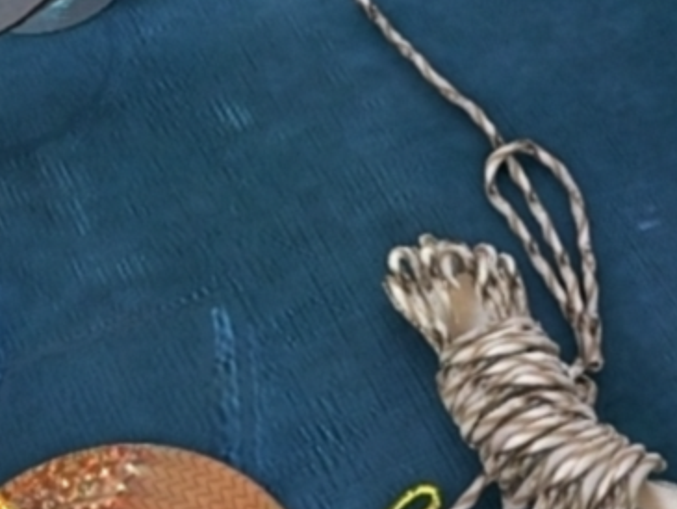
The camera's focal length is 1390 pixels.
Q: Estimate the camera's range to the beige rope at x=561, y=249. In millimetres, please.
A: 534 mm
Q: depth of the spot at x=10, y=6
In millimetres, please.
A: 234 mm
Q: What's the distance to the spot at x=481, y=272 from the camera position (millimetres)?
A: 498 mm
